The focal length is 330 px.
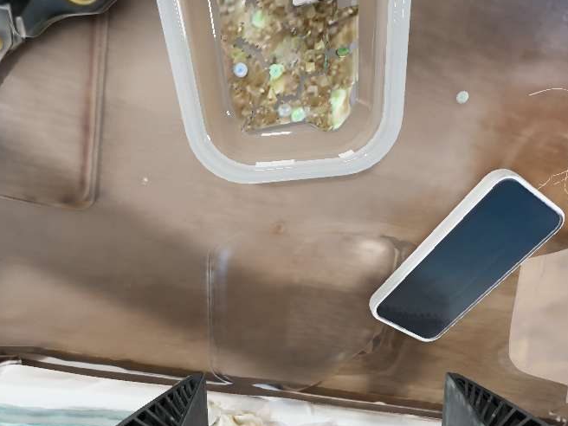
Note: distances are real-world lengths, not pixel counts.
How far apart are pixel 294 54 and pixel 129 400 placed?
0.288 metres

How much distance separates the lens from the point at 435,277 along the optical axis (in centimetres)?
26.8

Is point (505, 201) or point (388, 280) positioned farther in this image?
point (388, 280)

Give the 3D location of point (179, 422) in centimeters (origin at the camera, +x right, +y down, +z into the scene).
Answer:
(-3.4, 6.8, 11.1)

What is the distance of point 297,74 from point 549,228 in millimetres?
230

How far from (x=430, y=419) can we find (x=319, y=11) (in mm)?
374

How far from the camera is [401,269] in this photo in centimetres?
26.9

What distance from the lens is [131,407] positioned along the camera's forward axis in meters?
0.275

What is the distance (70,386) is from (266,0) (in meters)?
0.310

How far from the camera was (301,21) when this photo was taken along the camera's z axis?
17.6 centimetres

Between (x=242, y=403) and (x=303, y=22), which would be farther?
(x=242, y=403)

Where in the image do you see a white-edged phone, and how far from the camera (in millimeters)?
[505,238], 253 millimeters

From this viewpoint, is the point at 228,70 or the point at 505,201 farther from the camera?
the point at 505,201

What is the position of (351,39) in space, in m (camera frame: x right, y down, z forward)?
(0.040, -0.101, 0.185)

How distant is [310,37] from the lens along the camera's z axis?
182mm

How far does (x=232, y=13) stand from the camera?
0.582 ft

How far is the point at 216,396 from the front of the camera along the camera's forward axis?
0.957 ft

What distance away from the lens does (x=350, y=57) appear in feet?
0.622
